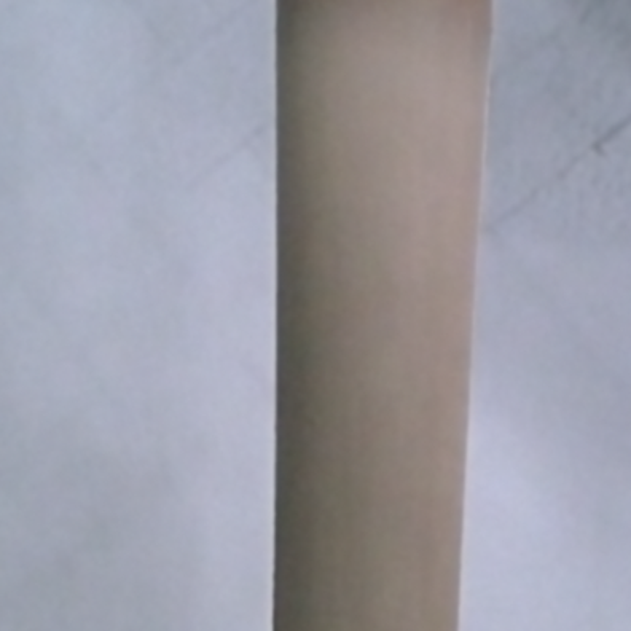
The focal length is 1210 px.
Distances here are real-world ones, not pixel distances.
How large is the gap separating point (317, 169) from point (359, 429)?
0.061ft

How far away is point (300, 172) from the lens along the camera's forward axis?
8.8cm

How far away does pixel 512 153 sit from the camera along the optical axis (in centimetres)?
21.7

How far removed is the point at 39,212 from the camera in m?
0.22

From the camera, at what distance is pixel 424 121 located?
86 mm

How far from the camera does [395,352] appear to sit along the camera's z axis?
8.5 centimetres

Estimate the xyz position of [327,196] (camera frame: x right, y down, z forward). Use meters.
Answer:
(0.001, -0.008, 0.086)

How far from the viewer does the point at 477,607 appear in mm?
206

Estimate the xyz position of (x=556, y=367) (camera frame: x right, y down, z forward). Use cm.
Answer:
(4.2, 0.9, 21.1)

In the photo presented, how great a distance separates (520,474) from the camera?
20.8 cm

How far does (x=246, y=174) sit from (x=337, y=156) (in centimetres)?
13.4

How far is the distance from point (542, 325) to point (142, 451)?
0.241 feet

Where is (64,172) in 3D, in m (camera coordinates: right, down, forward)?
(-0.045, -0.026, 0.222)

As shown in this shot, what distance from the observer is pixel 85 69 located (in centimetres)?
22.4

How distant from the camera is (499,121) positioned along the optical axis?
0.715 ft
